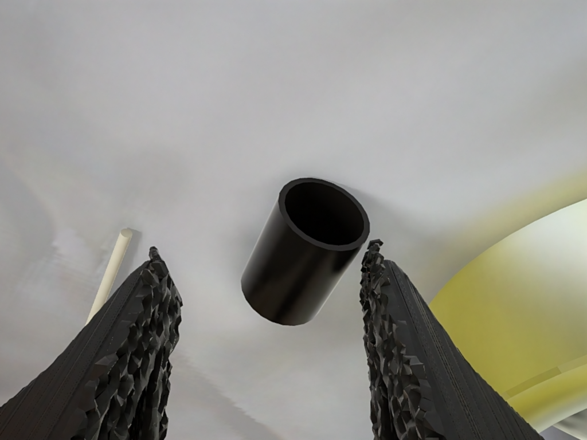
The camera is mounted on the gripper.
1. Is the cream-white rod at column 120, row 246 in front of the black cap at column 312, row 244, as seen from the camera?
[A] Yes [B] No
[B] No
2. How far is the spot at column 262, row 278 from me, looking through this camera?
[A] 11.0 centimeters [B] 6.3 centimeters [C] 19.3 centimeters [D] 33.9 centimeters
[A] 11.0 centimeters
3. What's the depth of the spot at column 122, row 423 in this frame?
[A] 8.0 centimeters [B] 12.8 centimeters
[A] 8.0 centimeters
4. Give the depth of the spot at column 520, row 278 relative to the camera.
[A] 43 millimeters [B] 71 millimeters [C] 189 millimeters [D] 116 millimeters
[D] 116 millimeters
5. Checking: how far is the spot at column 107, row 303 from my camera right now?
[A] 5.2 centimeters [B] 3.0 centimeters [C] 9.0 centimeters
[C] 9.0 centimeters
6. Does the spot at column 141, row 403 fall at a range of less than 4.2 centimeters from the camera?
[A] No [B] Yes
[A] No
